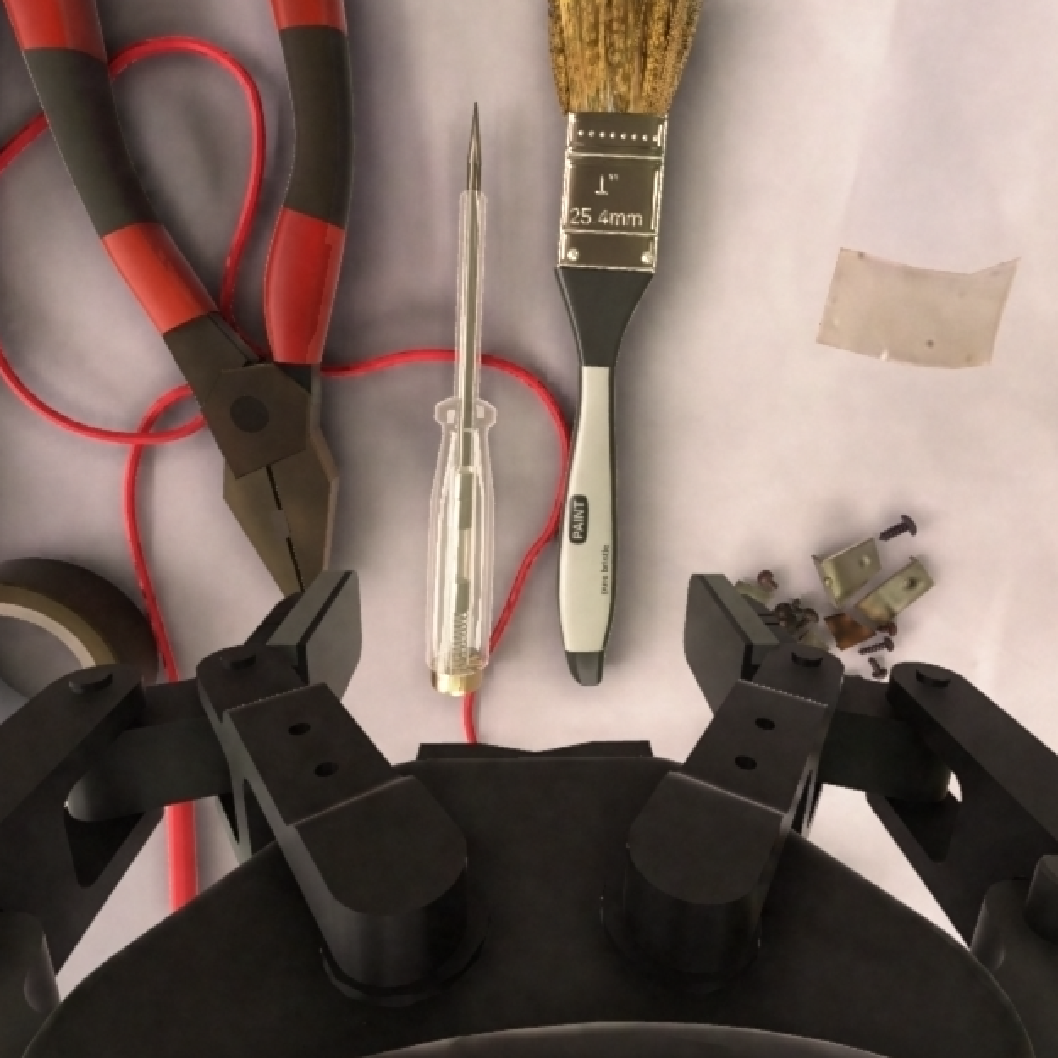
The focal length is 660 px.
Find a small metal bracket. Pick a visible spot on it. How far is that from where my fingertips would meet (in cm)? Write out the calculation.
Where the fingertips would meet: pixel (526, 607), depth ~ 15.4 cm
Small metal bracket: pixel (913, 578), depth ~ 21.5 cm
Ahead = object depth - fingertip depth = 21.5 - 15.4 = 6.1 cm
Right of the fingertips ~ 12.3 cm
Down from the fingertips ~ -0.1 cm
Straight-line distance = sqrt(ahead**2 + right**2 + down**2) = sqrt(6.1**2 + 12.3**2 + (-0.1)**2) = 13.7 cm
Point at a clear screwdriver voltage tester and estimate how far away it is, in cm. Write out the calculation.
Position in the image: (451, 554)
Edge pixels: (455, 695), (477, 110)
Span in the image = sqrt((477 - 455)**2 + (695 - 110)**2) = 585 px
Physical span ~ 15.9 cm
Distance = focal length * physical span / span in the image = 660 * 15.9 / 585 = 17.9 cm
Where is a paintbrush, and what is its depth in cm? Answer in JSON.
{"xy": [632, 58], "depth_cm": 15.9}
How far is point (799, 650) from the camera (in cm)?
10.9
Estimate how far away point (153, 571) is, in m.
0.202
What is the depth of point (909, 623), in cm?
22.5
